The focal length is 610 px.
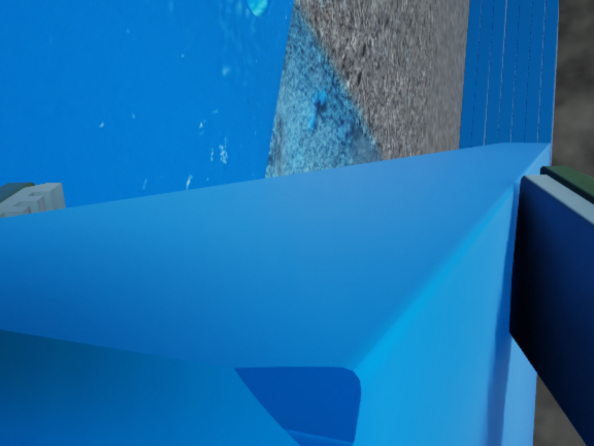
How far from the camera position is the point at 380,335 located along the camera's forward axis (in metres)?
0.020

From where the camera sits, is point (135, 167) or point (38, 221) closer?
point (38, 221)

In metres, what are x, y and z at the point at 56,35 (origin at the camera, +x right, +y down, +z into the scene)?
(-0.089, -0.069, 0.227)

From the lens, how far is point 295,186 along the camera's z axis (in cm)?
7.8

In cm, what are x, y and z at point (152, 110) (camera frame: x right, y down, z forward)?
(-6.7, -5.1, 28.1)

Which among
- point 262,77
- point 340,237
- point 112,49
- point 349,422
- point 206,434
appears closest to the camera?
point 206,434

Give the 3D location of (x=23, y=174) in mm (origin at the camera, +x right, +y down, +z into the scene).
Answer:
(-96, -17, 216)

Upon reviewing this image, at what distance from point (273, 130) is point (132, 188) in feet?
1.084

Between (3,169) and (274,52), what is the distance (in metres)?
0.227

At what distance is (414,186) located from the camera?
7.8cm

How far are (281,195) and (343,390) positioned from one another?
8.2 cm

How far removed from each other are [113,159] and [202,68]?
8.5 centimetres

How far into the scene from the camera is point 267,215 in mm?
50

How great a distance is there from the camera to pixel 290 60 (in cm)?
64.7

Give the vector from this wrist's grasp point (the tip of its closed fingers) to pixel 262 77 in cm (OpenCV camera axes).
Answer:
(-2.1, -9.6, 30.0)

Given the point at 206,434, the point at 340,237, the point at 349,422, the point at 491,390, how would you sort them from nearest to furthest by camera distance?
the point at 206,434
the point at 340,237
the point at 491,390
the point at 349,422

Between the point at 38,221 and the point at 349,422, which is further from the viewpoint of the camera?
the point at 349,422

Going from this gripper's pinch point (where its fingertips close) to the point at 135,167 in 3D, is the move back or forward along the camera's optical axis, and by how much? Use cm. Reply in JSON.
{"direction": "forward", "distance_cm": 19.0}

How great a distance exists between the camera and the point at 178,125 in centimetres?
30.2

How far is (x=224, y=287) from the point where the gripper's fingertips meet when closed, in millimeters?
56

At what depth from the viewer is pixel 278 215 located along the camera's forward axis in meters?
0.050

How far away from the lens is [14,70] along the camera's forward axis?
0.210m

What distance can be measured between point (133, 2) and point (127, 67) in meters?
0.029

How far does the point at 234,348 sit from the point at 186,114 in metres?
0.299

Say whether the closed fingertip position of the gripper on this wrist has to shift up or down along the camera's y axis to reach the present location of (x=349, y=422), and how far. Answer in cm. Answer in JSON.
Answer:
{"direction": "down", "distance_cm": 4.1}

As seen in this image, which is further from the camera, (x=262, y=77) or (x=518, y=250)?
(x=262, y=77)

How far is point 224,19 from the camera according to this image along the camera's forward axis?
33.7 centimetres
